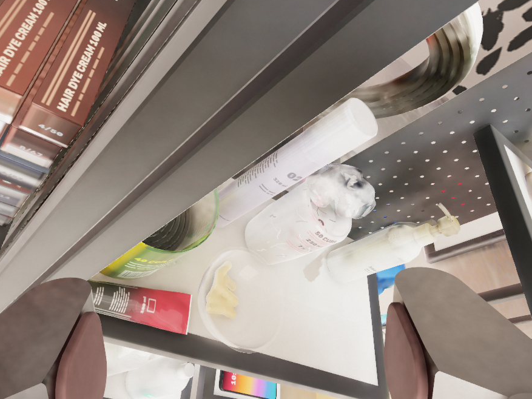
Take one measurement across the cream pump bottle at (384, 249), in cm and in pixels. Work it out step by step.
True size ~ 5.8 cm
Opposite edges: (378, 231), (390, 267)
Size in the image = sqrt((390 - 378)**2 + (267 - 231)**2) = 38 px
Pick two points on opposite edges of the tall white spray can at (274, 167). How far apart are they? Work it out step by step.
True size ~ 4.6 cm
Opposite edges: (267, 156), (288, 187)
Size in the image = sqrt((288 - 267)**2 + (187 - 156)**2) = 37 px
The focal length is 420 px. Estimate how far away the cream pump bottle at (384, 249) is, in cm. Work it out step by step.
Depth = focal length * true size / size in the image = 420 * 5.8 / 38 = 64.1 cm
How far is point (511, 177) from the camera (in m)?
0.51
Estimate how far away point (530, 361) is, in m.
0.10
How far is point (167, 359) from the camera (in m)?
0.93
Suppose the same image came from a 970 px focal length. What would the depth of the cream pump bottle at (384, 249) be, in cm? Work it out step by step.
Depth = focal length * true size / size in the image = 970 * 5.8 / 38 = 148.1 cm
